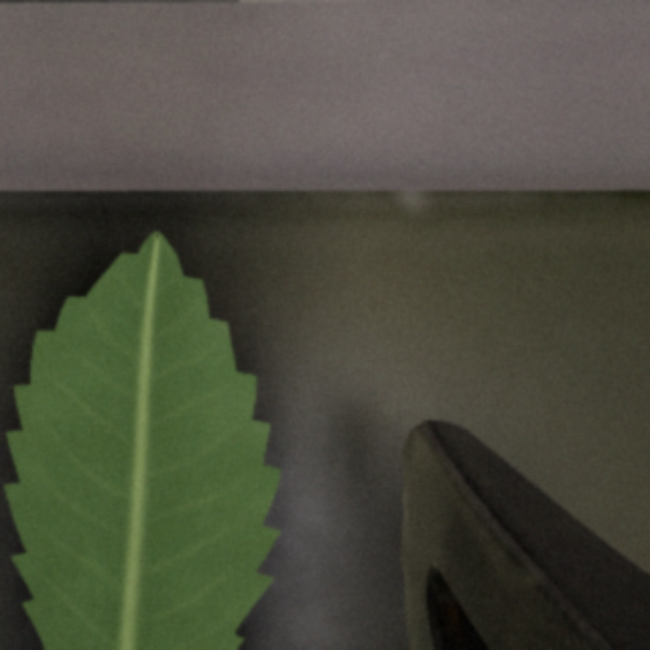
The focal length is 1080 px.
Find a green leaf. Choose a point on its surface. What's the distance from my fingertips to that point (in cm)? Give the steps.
Where the fingertips would meet: at (142, 469), depth ≈ 11.3 cm
Green leaf: at (185, 480), depth ≈ 15.0 cm
Forward = object depth − fingertip depth = 15.0 − 11.3 = 3.7 cm
Right of the fingertips ≈ 0.5 cm
Down from the fingertips ≈ 0.6 cm
Total distance = √(forward² + right² + down²) = √(3.7² + 0.5² + 0.6²) = 3.8 cm
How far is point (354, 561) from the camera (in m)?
0.152
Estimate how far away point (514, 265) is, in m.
0.158
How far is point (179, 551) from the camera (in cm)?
14.7
